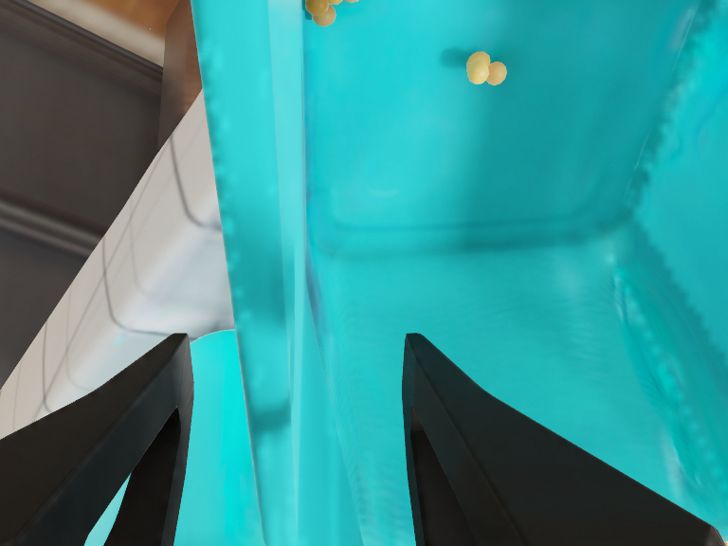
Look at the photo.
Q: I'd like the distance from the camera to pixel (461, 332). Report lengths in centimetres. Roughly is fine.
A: 25cm
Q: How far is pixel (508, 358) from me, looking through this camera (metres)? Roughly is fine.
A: 0.24m
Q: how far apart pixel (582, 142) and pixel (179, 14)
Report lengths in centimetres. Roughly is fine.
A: 82cm
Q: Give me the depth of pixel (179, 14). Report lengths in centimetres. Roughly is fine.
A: 96cm
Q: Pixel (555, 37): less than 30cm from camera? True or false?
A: true
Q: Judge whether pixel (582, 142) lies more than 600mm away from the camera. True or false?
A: false
